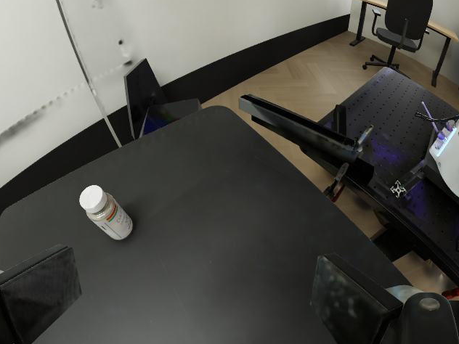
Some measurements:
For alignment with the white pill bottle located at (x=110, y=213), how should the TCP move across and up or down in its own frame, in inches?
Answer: The gripper should go 5.6 inches left and 1.5 inches down.
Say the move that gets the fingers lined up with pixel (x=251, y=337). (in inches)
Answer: 2.3 inches right and 8.0 inches down, roughly.
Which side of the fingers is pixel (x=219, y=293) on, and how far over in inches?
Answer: Around 0.6 inches right.
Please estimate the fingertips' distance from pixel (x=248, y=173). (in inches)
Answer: Roughly 13.8 inches.
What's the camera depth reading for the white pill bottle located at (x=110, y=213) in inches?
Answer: Its depth is about 11.5 inches.
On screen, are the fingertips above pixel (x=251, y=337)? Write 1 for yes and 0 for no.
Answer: 1.
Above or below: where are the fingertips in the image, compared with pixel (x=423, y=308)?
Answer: In the image, the fingertips are above pixel (x=423, y=308).
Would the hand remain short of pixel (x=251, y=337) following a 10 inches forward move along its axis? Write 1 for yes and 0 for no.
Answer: 0
